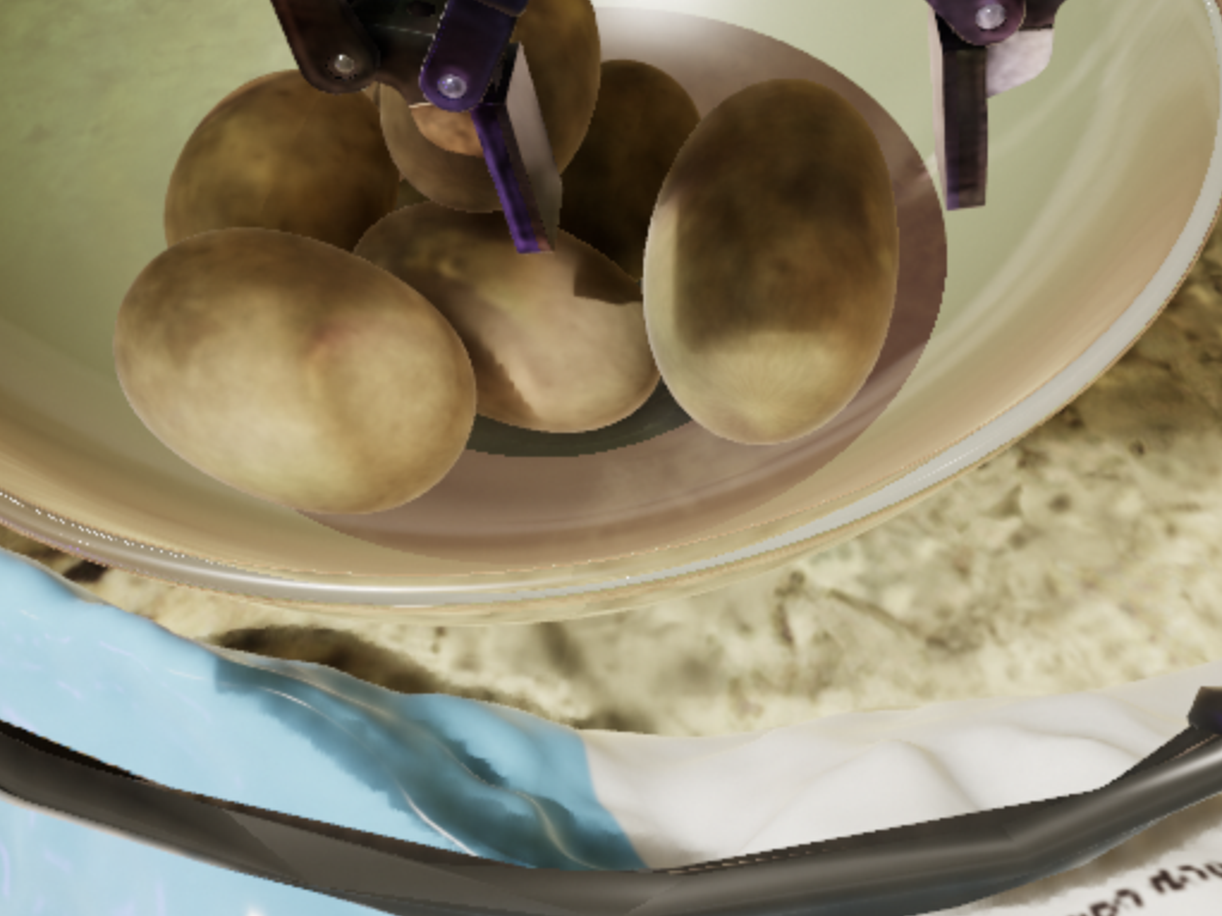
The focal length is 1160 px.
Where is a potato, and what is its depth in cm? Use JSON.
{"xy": [228, 333], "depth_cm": 21.3}
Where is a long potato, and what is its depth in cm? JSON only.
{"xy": [768, 290], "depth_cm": 22.1}
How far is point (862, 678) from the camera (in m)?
0.254
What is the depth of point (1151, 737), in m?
0.162
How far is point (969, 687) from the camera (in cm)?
25.1
